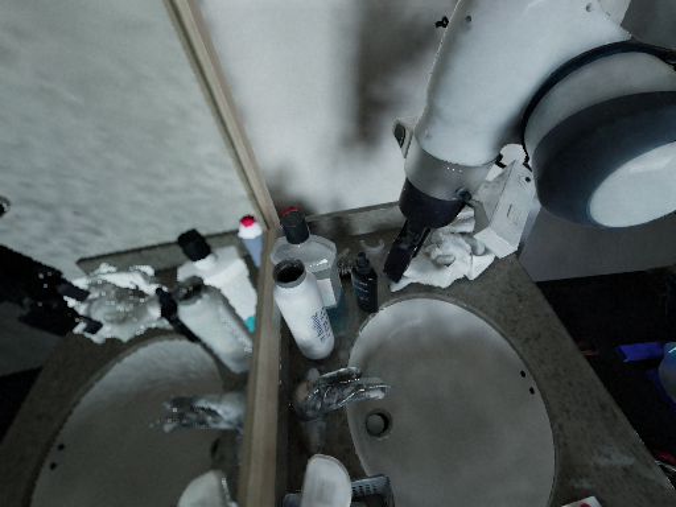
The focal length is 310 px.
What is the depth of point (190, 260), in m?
0.34
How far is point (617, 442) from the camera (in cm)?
47.0
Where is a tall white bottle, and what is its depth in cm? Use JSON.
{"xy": [310, 328], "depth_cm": 52.2}
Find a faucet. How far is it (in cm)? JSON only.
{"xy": [314, 427], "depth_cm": 53.0}
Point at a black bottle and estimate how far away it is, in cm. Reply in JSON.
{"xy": [370, 305], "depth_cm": 65.5}
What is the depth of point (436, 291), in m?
0.70
